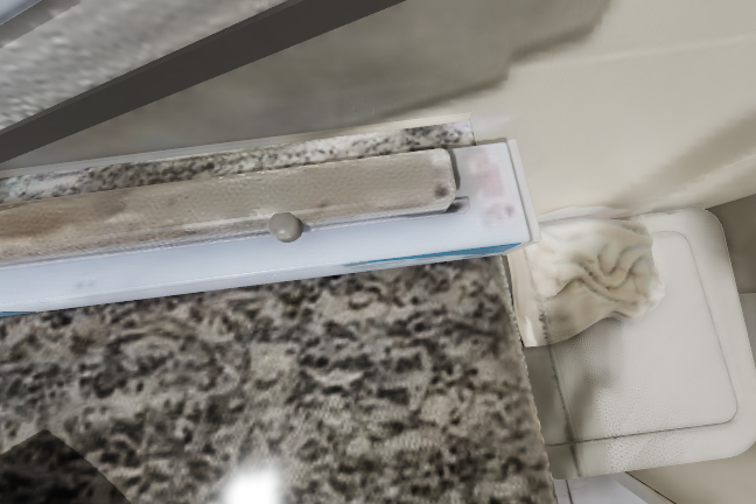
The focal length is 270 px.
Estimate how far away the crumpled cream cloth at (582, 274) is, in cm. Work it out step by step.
True span ≈ 14.5 cm
Opposite edges: (569, 219), (595, 323)
Apparent span = √((595 - 569)² + (323 - 219)²) = 107 px
Depth = focal length · true span / apparent span = 270 · 14.5 / 107 = 36.6 cm
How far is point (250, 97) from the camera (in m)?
0.119
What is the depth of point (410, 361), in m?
0.124
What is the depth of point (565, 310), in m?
0.351
